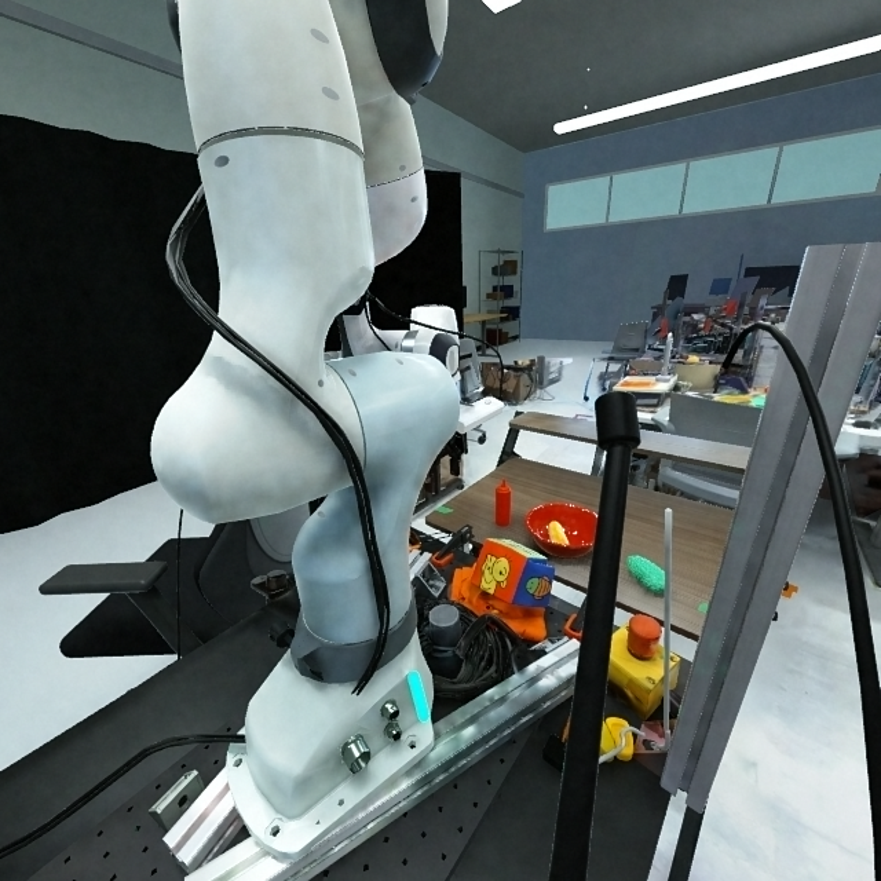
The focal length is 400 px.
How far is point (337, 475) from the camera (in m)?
0.304
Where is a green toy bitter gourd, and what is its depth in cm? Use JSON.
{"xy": [657, 580], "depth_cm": 69.1}
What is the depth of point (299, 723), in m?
0.358
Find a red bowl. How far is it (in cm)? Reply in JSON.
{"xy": [584, 534], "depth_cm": 85.8}
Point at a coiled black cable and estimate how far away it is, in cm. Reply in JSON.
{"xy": [478, 684], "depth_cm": 49.8}
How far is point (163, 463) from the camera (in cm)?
25.2
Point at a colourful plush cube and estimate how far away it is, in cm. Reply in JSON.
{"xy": [514, 570], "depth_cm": 58.9}
